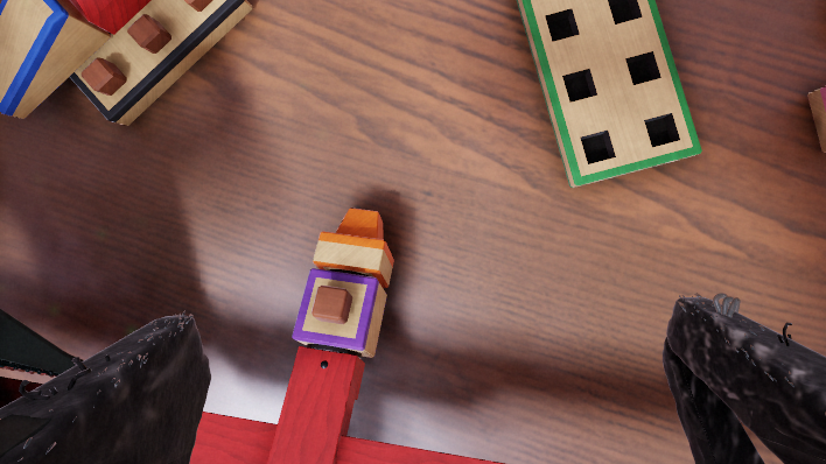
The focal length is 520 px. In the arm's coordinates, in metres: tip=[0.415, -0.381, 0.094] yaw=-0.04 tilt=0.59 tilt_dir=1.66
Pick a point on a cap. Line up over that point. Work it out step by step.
Cap: pixel (344, 250)
Spot straight below the gripper: (463, 268)
Error right in the image ≈ -0.054 m
Error up in the image ≈ 0.012 m
Image right, in the arm's axes = (cos(yaw), sin(yaw)) = (cos(-0.04), sin(-0.04)) = (0.999, -0.040)
Image up, in the arm's axes = (-sin(yaw), cos(yaw)) = (0.040, 0.999)
Move = error right × image right + error up × image up = -0.054 × (0.999, -0.040) + 0.012 × (0.040, 0.999) = (-0.053, 0.014) m
Target = tip + move = (0.415, -0.381) + (-0.053, 0.014) = (0.362, -0.367) m
Distance to move = √((-0.053)² + 0.014²) = 0.055 m
Lined up before moving (within 0.02 m)? 0.055 ≥ 0.02, so no
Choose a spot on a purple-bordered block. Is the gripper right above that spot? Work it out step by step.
Purple-bordered block: pixel (326, 307)
Spot straight below the gripper: (463, 268)
Error right in the image ≈ -0.057 m
Error up in the image ≈ -0.010 m
Image right, in the arm's axes = (cos(yaw), sin(yaw)) = (cos(-0.04), sin(-0.04)) = (0.999, -0.040)
Image up, in the arm's axes = (-sin(yaw), cos(yaw)) = (0.040, 0.999)
Move = error right × image right + error up × image up = -0.057 × (0.999, -0.040) + (-0.010) × (0.040, 0.999) = (-0.057, -0.008) m
Target = tip + move = (0.415, -0.381) + (-0.057, -0.008) = (0.358, -0.389) m
Distance to move = √((-0.057)² + (-0.008)²) = 0.058 m
Lined up (within 0.02 m)? 0.058 ≥ 0.02, so no
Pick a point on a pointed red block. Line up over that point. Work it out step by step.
Pointed red block: pixel (110, 9)
Spot straight below the gripper: (463, 268)
Error right in the image ≈ -0.172 m
Error up in the image ≈ 0.134 m
Image right, in the arm's axes = (cos(yaw), sin(yaw)) = (cos(-0.04), sin(-0.04)) = (0.999, -0.040)
Image up, in the arm's axes = (-sin(yaw), cos(yaw)) = (0.040, 0.999)
Move = error right × image right + error up × image up = -0.172 × (0.999, -0.040) + 0.134 × (0.040, 0.999) = (-0.166, 0.141) m
Target = tip + move = (0.415, -0.381) + (-0.166, 0.141) = (0.249, -0.240) m
Distance to move = √((-0.166)² + 0.141²) = 0.218 m
Lined up before moving (within 0.02 m)? 0.218 ≥ 0.02, so no
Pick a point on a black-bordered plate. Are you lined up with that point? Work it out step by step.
Black-bordered plate: pixel (175, 36)
Spot straight below the gripper: (463, 268)
Error right in the image ≈ -0.146 m
Error up in the image ≈ 0.124 m
Image right, in the arm's axes = (cos(yaw), sin(yaw)) = (cos(-0.04), sin(-0.04)) = (0.999, -0.040)
Image up, in the arm's axes = (-sin(yaw), cos(yaw)) = (0.040, 0.999)
Move = error right × image right + error up × image up = -0.146 × (0.999, -0.040) + 0.124 × (0.040, 0.999) = (-0.141, 0.130) m
Target = tip + move = (0.415, -0.381) + (-0.141, 0.130) = (0.274, -0.251) m
Distance to move = √((-0.141)² + 0.130²) = 0.192 m
Lined up (within 0.02 m)? 0.192 ≥ 0.02, so no
